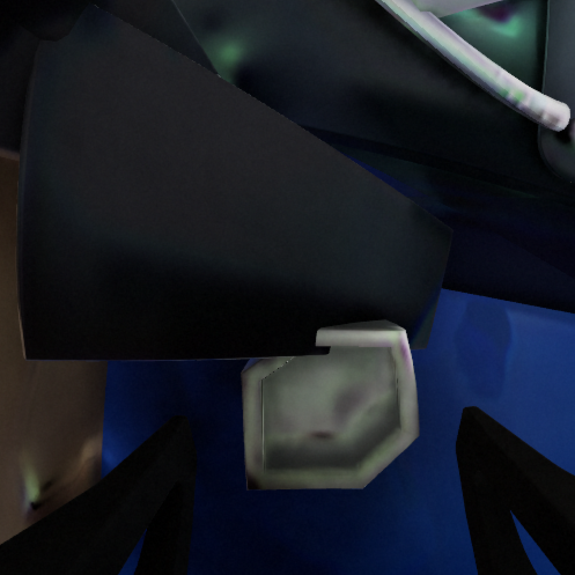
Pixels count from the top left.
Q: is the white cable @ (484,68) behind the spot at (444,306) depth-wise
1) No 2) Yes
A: 1
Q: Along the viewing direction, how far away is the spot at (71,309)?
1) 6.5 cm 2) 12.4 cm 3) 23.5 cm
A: 1
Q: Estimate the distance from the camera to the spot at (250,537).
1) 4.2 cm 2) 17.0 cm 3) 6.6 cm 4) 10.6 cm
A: 2
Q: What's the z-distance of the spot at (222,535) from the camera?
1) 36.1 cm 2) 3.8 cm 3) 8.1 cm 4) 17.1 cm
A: 4
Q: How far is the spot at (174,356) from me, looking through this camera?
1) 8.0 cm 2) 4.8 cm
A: 1
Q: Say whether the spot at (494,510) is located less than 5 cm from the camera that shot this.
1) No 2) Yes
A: 1
